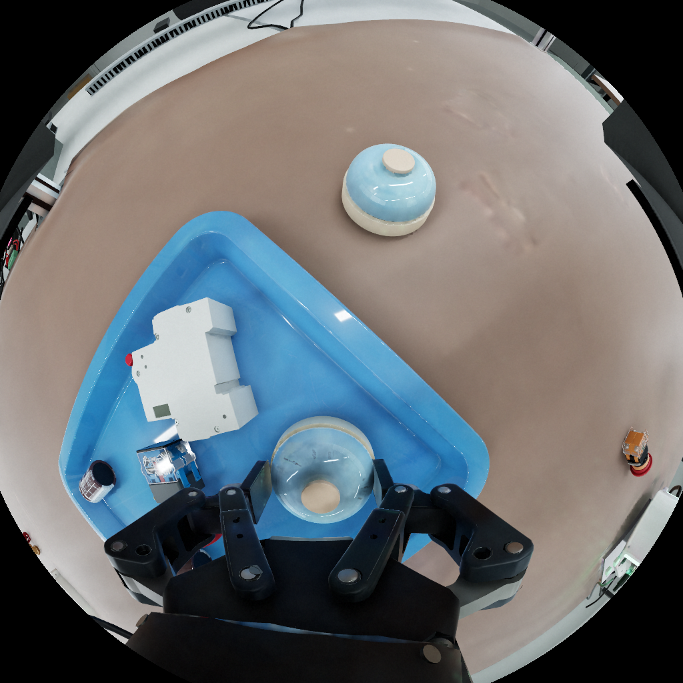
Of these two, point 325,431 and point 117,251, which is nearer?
point 325,431

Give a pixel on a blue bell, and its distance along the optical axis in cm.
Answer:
(315,468), 11.8 cm

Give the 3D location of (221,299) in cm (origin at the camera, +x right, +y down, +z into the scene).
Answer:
(-8.1, -2.9, 16.0)

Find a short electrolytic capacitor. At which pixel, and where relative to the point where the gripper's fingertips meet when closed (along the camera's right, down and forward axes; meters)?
(91,489), offset (-0.212, 0.049, -0.023)

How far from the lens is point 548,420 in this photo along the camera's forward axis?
0.164 meters

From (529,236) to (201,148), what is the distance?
311 mm

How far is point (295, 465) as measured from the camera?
4.69 inches

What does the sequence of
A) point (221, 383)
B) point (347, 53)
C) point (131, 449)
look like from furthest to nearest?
point (347, 53), point (131, 449), point (221, 383)

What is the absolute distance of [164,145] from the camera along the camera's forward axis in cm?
16.9

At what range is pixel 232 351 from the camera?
0.155m

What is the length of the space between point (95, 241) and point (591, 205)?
57.0 centimetres

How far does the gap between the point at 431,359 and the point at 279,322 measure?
0.102 metres

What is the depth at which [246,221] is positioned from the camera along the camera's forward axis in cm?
13.5

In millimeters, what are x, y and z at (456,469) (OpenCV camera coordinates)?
(75, 83, 141)

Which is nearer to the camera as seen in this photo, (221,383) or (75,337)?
(221,383)

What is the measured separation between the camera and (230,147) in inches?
6.66

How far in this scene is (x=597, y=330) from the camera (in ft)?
0.553

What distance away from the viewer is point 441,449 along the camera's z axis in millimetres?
147

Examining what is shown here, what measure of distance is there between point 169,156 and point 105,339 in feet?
0.616
